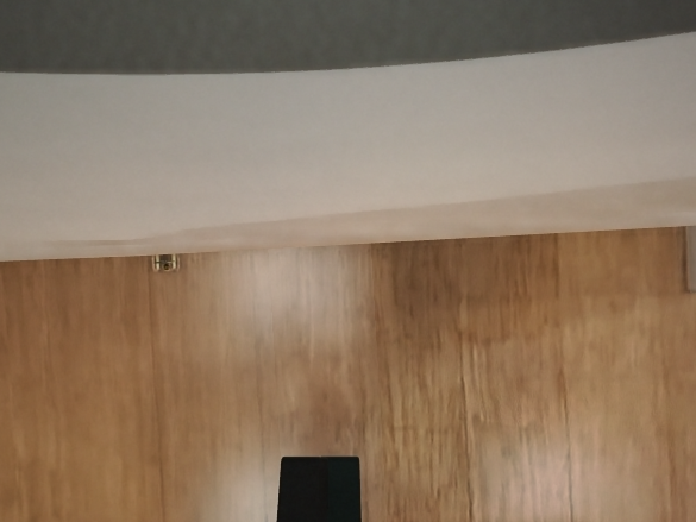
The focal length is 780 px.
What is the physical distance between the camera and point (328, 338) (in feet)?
3.430

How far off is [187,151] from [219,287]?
3.363 ft

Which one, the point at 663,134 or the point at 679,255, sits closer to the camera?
the point at 663,134

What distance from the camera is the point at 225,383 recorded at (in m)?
1.043

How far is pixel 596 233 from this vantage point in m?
1.052

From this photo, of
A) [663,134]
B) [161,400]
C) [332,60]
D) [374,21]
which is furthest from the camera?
[161,400]

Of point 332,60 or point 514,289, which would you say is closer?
point 332,60

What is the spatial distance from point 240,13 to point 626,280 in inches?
39.69

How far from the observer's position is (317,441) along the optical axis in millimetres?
1047

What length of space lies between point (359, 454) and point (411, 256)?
10.81 inches

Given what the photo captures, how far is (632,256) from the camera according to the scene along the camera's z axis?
1053 mm

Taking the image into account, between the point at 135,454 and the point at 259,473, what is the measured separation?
6.60 inches

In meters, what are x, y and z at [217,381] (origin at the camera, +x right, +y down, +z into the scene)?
(-0.174, 0.160, 1.043)

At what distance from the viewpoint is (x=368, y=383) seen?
41.25 inches

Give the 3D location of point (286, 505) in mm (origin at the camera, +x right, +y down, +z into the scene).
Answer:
(-8, 32, 102)

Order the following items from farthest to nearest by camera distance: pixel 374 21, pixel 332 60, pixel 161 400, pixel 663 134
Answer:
1. pixel 161 400
2. pixel 332 60
3. pixel 374 21
4. pixel 663 134

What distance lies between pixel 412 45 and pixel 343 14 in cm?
2.7

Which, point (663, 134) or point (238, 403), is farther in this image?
point (238, 403)

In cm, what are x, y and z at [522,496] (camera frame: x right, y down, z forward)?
(23.5, 31.7, 105.5)

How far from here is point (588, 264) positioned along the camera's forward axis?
3.452 ft

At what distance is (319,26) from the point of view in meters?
0.137

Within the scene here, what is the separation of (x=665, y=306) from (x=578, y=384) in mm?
158

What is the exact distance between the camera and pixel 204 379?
1042 millimetres
